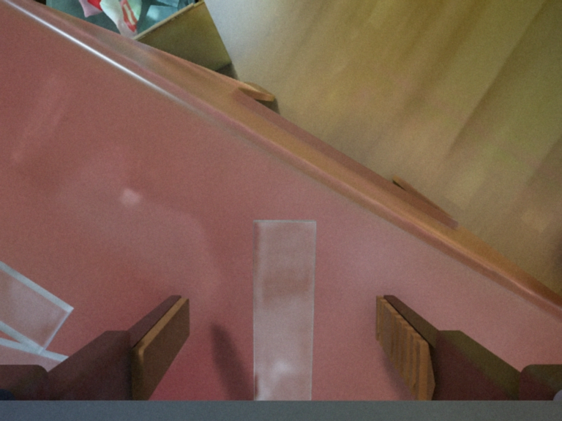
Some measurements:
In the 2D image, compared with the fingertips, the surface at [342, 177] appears higher.
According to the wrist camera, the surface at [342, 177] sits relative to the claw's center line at 5.2 centimetres up.
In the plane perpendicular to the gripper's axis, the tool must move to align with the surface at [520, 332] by 10.8 centimetres right and 1.8 centimetres down.
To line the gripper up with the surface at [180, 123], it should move 4.1 centimetres left and 7.3 centimetres up.
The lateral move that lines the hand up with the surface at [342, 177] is 3.0 centimetres right.
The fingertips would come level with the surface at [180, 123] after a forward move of 1.6 centimetres.
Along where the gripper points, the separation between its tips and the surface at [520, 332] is 2.5 centimetres.
